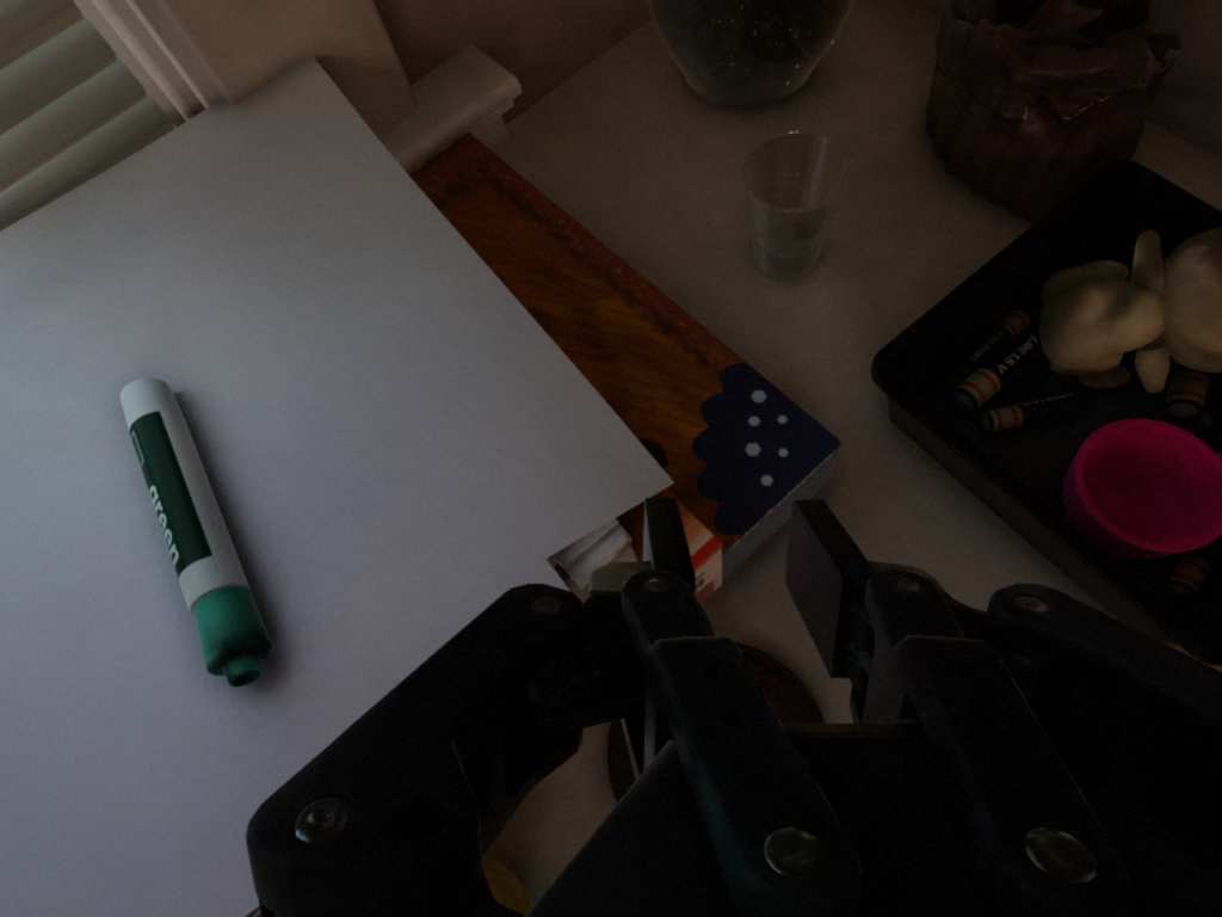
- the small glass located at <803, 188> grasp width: 4.9 cm
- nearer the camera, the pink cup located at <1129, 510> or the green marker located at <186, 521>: The green marker
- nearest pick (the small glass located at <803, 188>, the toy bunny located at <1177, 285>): The toy bunny
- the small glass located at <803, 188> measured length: 7.3 cm
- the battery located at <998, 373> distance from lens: 35.4 cm
